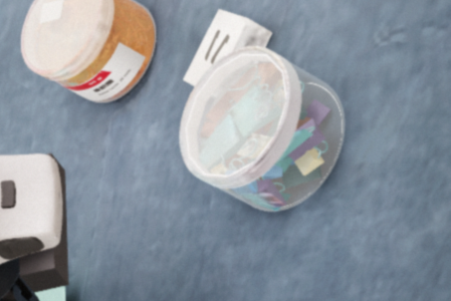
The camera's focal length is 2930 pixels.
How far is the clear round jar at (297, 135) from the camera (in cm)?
208.4
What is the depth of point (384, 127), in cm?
205.0
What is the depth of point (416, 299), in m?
1.969
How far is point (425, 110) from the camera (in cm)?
202.8
